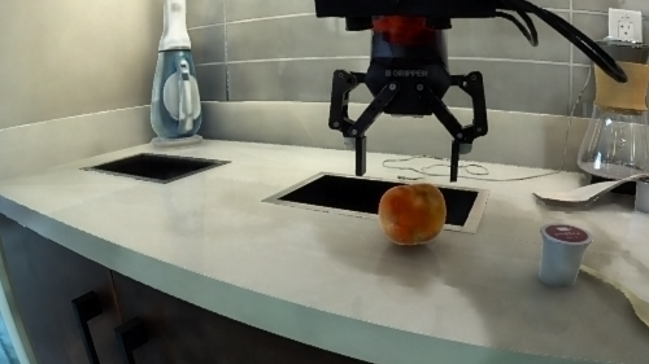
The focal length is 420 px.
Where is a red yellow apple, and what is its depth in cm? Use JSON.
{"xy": [423, 218], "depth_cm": 37.8}
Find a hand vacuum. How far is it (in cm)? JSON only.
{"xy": [179, 90], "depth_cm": 96.6}
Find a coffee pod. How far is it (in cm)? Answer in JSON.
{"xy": [560, 238], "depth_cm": 30.0}
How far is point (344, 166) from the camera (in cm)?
76.7
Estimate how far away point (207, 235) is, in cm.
45.8
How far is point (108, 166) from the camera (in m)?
0.855
